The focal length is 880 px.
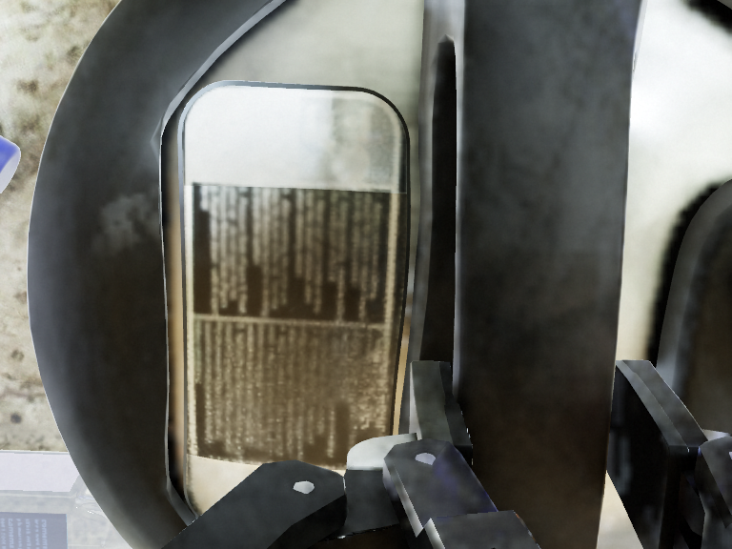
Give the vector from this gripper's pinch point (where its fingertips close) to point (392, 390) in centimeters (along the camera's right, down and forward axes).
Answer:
(-2.5, 0.2, 3.2)

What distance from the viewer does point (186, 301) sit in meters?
0.200

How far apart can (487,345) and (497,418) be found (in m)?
0.013

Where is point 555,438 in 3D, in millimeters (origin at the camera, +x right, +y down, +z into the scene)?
(32, 28, 148)

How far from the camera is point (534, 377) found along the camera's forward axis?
0.476 ft

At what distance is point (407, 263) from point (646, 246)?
52mm

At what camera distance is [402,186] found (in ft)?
0.625

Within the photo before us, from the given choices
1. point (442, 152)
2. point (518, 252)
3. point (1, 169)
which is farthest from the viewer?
point (1, 169)

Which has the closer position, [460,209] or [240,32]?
[460,209]

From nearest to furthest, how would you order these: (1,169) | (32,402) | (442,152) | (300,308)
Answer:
(442,152) < (300,308) < (1,169) < (32,402)

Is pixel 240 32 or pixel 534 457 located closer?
pixel 534 457

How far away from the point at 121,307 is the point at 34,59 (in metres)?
0.281

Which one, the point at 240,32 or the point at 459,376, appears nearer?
the point at 459,376

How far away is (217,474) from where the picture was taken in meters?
0.212

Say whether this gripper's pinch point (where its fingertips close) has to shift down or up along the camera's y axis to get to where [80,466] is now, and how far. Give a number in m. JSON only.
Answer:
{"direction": "down", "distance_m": 0.023}

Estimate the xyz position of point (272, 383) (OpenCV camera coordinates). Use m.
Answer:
(-0.022, 0.025, 0.204)

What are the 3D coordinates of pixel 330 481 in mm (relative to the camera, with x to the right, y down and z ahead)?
(-5, 28, 118)

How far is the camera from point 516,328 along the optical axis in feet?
0.472

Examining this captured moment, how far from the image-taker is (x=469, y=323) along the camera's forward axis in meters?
0.145

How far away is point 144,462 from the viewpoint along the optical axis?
21.0cm

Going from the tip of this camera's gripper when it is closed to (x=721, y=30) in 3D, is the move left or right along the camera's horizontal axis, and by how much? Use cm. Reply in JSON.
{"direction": "right", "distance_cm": 4.5}

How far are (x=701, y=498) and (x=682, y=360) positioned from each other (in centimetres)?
7.6

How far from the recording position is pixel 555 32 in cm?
14.9

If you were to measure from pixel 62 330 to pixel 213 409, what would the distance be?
3.9 cm

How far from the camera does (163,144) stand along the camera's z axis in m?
0.193

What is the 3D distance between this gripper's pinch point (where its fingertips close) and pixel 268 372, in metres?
0.063
